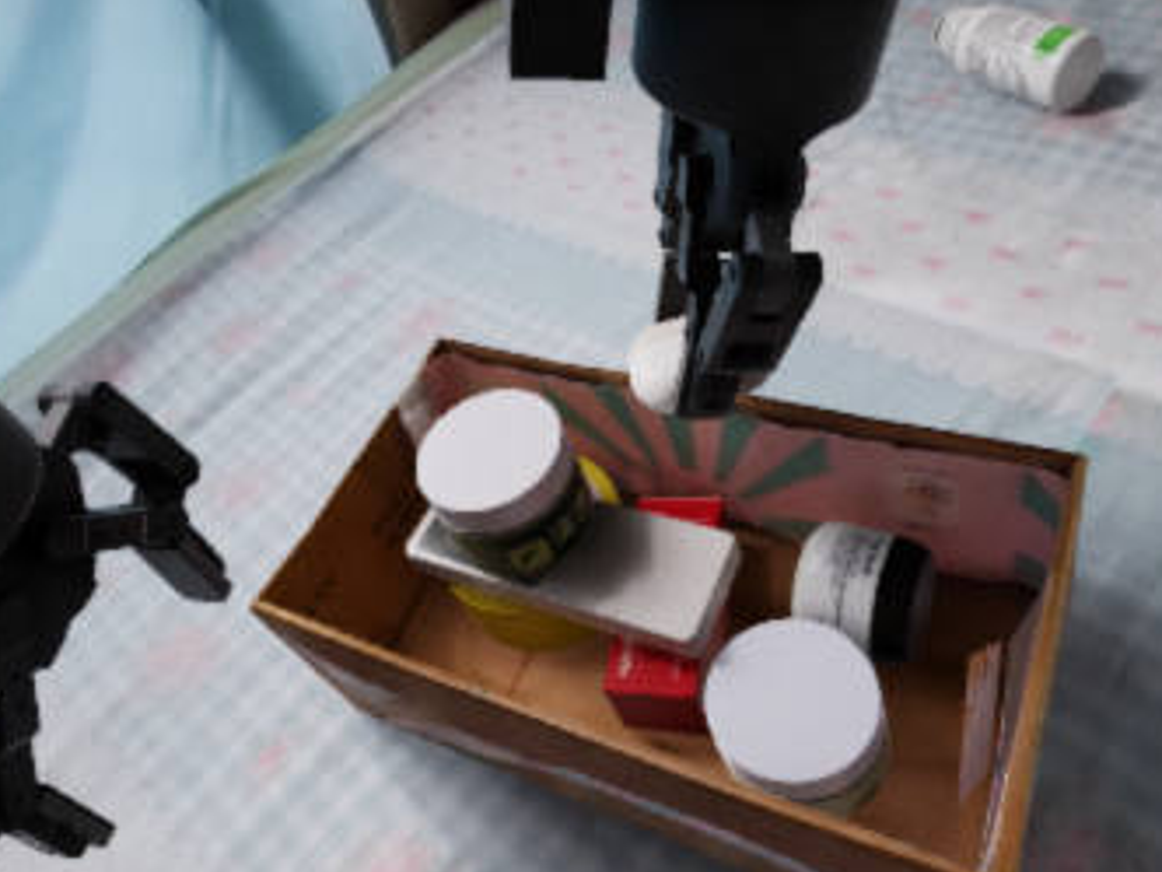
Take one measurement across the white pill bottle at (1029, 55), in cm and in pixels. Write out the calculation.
Physical span ≈ 9.0 cm
Edge pixels: (959, 32), (1098, 78)
Apparent span = √((1098 − 959)² + (78 − 32)²) = 146 px
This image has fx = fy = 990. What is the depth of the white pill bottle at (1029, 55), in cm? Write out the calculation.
Distance = focal length × physical span / apparent span = 990 × 9.0 / 146 = 61.0 cm
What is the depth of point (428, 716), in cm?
43.0
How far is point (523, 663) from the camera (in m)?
0.477
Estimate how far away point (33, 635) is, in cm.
29.4
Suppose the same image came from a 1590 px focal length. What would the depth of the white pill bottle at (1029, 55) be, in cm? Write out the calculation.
Distance = focal length × physical span / apparent span = 1590 × 9.0 / 146 = 98.0 cm
